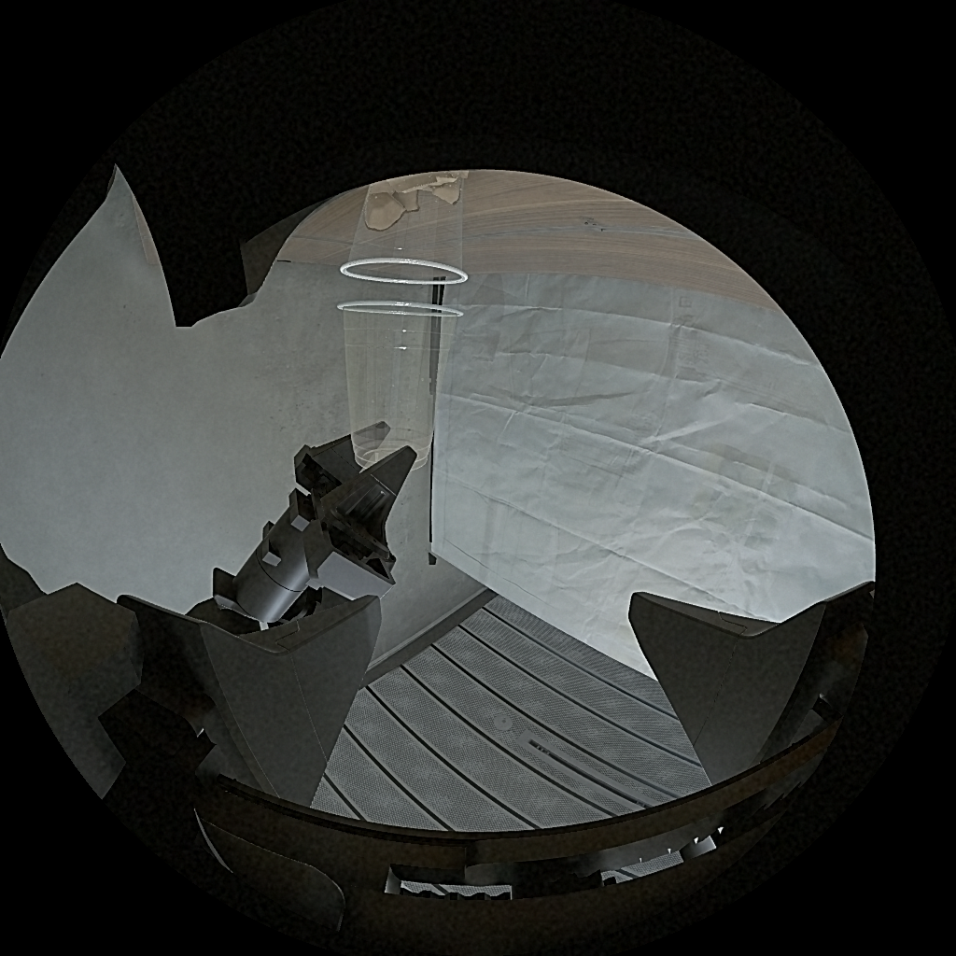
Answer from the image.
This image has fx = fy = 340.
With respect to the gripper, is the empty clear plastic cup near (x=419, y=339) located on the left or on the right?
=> left
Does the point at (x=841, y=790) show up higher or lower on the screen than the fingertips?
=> lower
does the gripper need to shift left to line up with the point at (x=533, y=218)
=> no
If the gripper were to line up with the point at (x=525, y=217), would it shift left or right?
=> right
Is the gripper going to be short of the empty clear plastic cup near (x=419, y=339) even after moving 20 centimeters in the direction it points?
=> no
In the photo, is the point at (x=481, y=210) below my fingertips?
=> no
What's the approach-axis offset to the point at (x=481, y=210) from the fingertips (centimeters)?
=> approximately 25.9 centimeters
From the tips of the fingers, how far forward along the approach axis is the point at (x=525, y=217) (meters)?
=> approximately 0.263 meters
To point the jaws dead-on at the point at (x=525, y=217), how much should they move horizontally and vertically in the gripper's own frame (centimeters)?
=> 4.8 centimeters right, then 34.3 centimeters up
